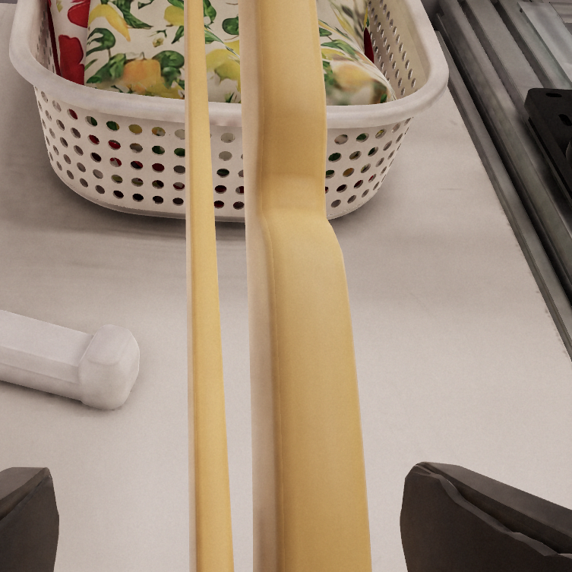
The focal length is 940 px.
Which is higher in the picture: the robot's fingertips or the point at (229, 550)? The robot's fingertips
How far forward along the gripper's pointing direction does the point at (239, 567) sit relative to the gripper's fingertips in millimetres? Approximately 137 mm
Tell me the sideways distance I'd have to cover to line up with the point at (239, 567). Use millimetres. 17 mm to the right
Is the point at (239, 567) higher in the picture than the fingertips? Nope
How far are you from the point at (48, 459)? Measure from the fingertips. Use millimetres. Approximately 292 mm
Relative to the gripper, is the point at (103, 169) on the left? Yep
